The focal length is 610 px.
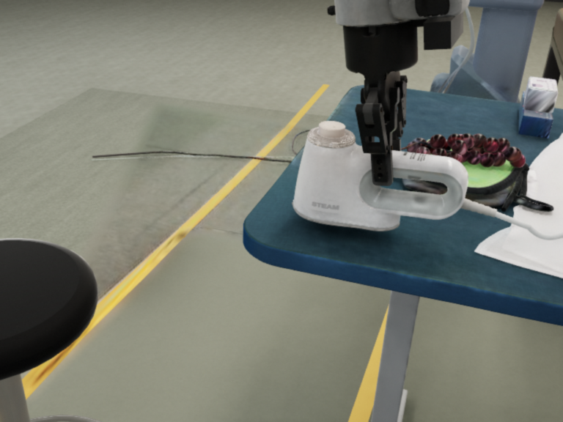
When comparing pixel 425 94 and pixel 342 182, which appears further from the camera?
pixel 425 94

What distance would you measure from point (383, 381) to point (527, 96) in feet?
1.92

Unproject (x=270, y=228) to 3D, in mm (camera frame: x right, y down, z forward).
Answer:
(-13, 22, 738)

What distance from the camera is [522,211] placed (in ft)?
2.63

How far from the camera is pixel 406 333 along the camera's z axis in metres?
1.11

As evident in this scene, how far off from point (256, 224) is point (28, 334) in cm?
29.0

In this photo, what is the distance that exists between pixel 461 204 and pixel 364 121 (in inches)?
5.83

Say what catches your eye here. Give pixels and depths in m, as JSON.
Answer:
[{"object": "white power cord", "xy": [540, 235], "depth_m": 0.671}, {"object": "dark blue patterned box", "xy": [542, 121], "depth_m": 1.039}, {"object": "white handheld steamer", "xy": [349, 193], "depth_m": 0.696}]

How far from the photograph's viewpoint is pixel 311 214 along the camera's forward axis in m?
0.71

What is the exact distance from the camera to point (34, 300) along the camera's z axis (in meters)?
0.75

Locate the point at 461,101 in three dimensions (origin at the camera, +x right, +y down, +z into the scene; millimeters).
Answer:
(357, -217, 1216)

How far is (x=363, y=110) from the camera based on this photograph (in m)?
0.60

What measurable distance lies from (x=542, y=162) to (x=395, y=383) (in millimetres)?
497

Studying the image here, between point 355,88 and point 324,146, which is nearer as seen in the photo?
point 324,146

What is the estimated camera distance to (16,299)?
0.75m

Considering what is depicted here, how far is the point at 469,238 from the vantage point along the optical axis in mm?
737

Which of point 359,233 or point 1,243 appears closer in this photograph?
point 359,233

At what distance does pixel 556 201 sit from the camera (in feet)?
2.72
